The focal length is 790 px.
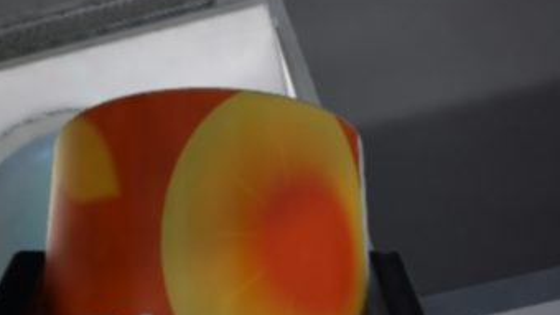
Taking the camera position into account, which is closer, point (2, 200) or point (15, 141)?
point (15, 141)

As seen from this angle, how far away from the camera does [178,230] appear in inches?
5.01

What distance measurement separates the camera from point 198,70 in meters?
0.41

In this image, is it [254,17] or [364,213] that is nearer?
[364,213]

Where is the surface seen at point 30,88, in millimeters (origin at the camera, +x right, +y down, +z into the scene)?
(-130, -36, 405)

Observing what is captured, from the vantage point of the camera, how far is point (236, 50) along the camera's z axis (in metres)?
0.41

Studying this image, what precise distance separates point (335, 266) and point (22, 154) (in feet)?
1.20

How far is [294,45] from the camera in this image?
1.248 feet

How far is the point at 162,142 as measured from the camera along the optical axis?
0.437 ft

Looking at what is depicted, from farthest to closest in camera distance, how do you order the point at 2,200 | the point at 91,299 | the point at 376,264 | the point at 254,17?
the point at 2,200
the point at 254,17
the point at 376,264
the point at 91,299

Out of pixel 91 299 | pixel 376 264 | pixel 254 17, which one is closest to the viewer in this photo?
pixel 91 299

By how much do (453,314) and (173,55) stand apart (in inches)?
12.18

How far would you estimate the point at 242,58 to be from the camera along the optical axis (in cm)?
41.2

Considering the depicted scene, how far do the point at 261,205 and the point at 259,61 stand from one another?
0.950 feet

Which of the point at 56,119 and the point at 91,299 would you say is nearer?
the point at 91,299

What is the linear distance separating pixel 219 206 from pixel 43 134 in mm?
310

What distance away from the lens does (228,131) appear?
134 millimetres

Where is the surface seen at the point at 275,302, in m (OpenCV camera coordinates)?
(-0.001, 0.023, 0.126)

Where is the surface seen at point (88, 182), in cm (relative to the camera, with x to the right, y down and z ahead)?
(-3.4, 0.4, 13.7)

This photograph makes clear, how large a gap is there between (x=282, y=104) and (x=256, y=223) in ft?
0.07

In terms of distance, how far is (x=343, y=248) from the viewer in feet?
0.46

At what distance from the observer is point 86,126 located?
0.14m

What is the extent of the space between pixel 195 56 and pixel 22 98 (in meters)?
0.09
